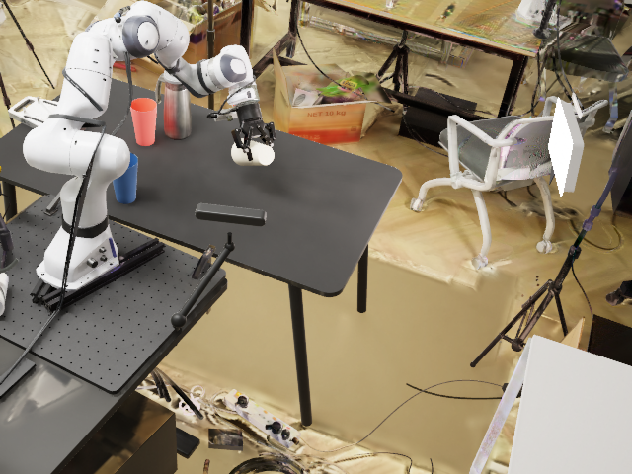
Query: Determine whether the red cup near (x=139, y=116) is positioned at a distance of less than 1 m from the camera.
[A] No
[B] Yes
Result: A
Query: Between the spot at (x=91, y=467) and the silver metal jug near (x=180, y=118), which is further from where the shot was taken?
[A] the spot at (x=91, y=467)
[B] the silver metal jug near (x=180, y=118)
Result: B
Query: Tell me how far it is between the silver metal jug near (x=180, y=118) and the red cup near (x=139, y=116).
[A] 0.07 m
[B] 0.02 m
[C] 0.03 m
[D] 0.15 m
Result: D
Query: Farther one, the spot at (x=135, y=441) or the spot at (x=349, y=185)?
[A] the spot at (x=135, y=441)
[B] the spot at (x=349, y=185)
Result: B
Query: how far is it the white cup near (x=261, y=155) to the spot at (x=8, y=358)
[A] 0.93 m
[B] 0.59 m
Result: A
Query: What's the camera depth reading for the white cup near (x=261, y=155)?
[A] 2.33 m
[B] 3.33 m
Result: A
